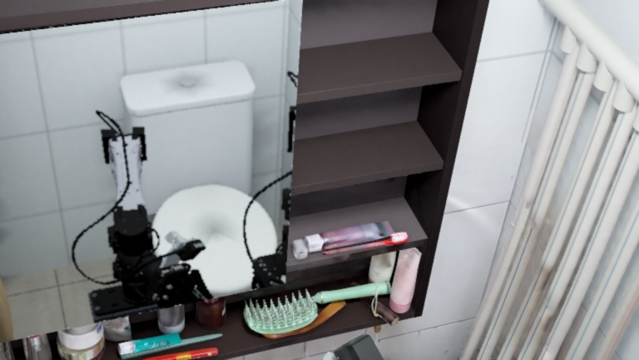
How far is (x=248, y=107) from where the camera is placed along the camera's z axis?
1.189 meters

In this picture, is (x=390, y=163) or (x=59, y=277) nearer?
(x=59, y=277)

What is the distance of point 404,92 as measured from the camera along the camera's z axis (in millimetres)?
1408

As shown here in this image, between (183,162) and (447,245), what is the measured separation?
0.679 meters

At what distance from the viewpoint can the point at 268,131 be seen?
122.8cm

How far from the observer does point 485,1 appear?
1.199 metres

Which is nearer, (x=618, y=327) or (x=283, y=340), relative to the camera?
(x=618, y=327)

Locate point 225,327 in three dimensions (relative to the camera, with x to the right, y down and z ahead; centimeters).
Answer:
(-16.1, 25.2, 155.6)

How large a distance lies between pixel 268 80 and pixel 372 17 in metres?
0.212

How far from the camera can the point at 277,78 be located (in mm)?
1175

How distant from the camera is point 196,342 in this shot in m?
1.528

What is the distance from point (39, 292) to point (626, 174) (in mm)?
835

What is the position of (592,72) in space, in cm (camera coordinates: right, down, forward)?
(39.2, -15.4, 131.1)

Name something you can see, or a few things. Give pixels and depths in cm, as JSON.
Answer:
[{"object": "dark wooden handle", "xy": [382, 310], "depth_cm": 158.4}, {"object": "wooden comb", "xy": [328, 313], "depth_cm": 158.1}, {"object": "brown dropper bottle", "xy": [217, 317], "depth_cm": 153.5}, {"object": "mint green hair brush", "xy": [258, 317], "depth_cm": 155.6}, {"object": "teal toothpaste tube", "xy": [147, 345], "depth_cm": 149.4}]

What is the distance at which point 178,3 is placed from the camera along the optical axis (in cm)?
105.6

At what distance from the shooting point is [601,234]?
4.402 ft

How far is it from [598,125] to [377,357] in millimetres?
475

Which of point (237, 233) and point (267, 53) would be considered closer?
point (267, 53)
